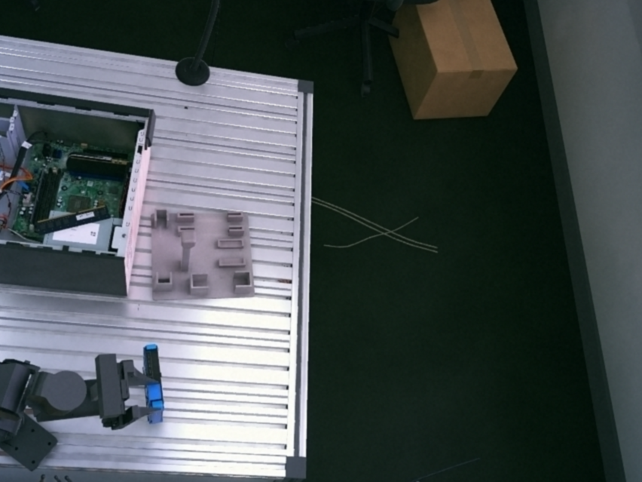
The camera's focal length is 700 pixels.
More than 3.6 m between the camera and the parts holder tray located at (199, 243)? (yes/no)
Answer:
no
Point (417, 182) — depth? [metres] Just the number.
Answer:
2.75
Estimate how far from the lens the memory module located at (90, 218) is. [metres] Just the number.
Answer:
1.35
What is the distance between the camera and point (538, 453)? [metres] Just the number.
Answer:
2.33
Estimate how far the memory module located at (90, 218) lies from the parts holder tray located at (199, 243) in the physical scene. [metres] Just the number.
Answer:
0.27
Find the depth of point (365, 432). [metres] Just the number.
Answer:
2.25
